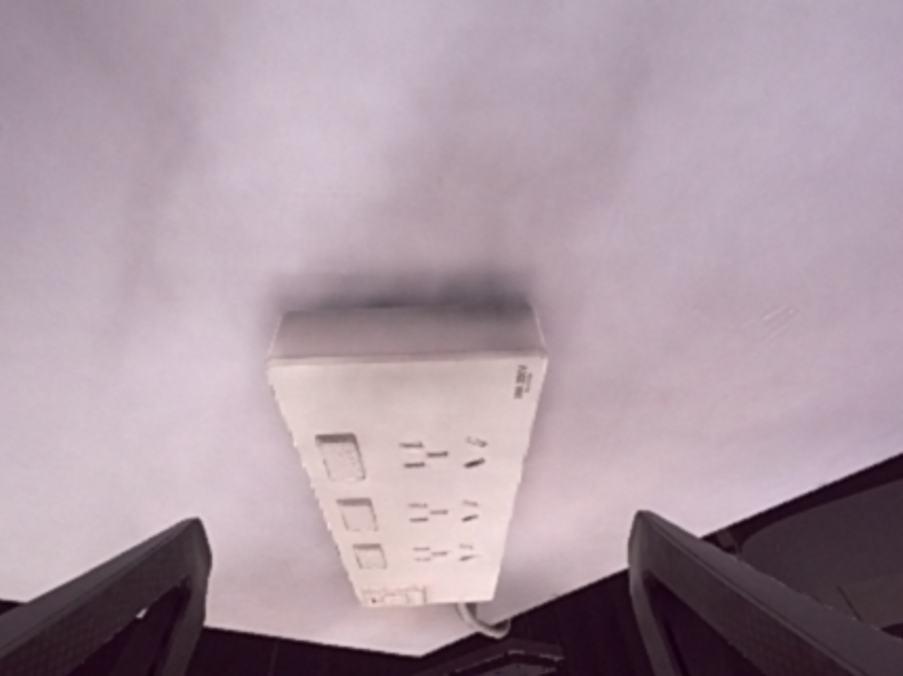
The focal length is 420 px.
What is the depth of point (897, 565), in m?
0.826
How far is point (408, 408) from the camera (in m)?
0.139
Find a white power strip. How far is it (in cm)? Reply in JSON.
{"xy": [418, 509], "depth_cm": 18.6}
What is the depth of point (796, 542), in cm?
73.2
